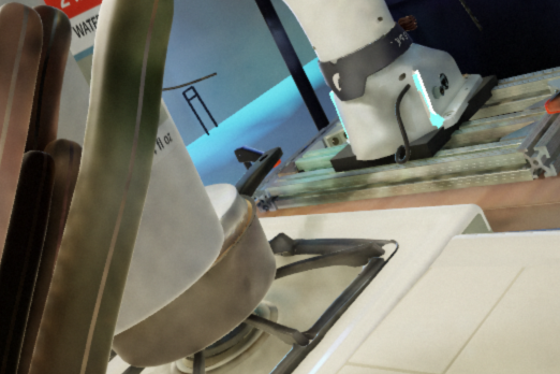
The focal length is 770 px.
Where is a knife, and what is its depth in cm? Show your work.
Location: (63, 362)
Endpoints: (75, 186), (145, 200)
Span in the image = √((145 - 75)² + (200 - 186)²) = 71 px
Physical span ≈ 2.2 cm
Distance from the camera = focal length × physical span / span in the image = 770 × 2.2 / 71 = 23.9 cm
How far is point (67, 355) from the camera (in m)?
0.223
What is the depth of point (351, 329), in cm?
53.2
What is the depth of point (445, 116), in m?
1.011
